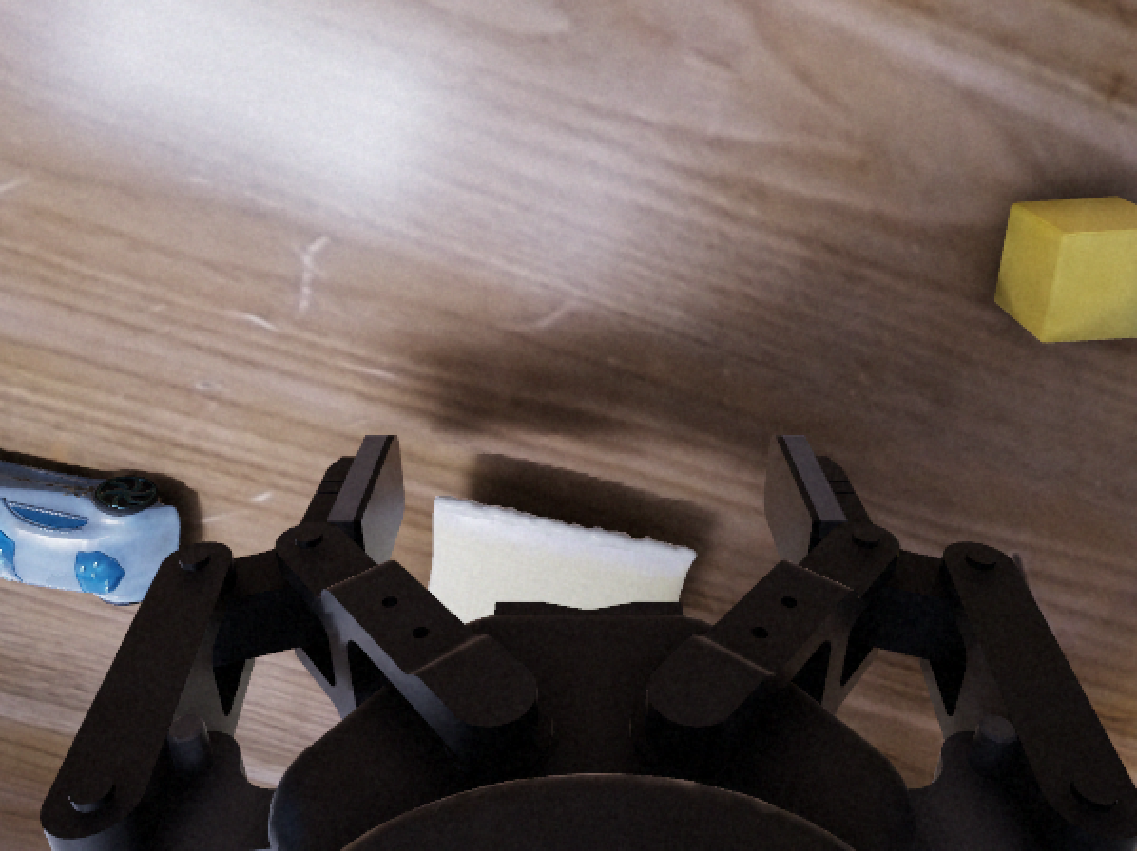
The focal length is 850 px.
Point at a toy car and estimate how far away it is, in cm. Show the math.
Pixel: (27, 508)
Edges: (23, 582), (44, 469)
Apparent size = √((44 − 23)² + (582 − 469)²) = 115 px
Real size ≈ 3.0 cm
Depth = focal length × real size / apparent size = 850 × 3.0 / 115 = 22.2 cm
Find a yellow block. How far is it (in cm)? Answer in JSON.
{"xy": [1122, 253], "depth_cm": 17.8}
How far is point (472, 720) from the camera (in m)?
0.108
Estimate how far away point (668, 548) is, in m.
0.220
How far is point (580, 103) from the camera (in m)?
0.188
